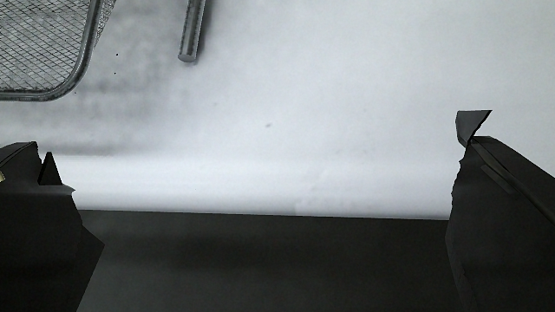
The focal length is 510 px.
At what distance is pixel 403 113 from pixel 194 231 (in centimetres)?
88.8

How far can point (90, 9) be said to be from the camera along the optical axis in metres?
0.22

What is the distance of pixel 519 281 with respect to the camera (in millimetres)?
69

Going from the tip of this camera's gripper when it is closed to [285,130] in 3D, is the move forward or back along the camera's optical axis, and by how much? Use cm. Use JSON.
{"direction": "forward", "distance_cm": 15.3}

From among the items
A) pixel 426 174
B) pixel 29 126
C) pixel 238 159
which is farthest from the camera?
pixel 29 126

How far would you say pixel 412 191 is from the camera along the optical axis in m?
0.23

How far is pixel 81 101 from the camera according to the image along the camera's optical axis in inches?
11.31

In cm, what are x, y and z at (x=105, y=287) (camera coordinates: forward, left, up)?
(105.4, 35.3, -26.9)

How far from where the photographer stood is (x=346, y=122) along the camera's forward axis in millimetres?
248

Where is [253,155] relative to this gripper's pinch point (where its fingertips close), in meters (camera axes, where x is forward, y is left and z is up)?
(0.149, 0.005, 0.006)

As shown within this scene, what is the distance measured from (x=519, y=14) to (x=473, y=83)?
51 millimetres

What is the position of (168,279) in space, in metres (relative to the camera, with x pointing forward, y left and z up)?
(1.038, 0.220, -0.249)

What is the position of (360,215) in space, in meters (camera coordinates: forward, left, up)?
(0.238, -0.038, -0.027)

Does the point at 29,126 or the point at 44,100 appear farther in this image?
the point at 29,126

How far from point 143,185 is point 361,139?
10.9cm

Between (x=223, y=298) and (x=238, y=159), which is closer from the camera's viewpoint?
(x=238, y=159)

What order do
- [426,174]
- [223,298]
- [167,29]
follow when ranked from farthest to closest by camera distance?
[223,298], [167,29], [426,174]

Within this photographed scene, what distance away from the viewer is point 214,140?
257 mm

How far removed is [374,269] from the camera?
3.190ft

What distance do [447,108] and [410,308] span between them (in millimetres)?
761

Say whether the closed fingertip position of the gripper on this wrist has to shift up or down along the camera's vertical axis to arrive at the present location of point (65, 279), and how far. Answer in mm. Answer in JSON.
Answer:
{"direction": "down", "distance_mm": 18}

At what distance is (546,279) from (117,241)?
1.12 m

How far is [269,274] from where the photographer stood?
100.5 cm

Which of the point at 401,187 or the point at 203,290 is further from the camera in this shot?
the point at 203,290

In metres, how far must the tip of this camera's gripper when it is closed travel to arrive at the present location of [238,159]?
0.15

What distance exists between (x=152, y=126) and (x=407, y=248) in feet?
2.63

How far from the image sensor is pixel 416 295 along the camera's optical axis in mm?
934
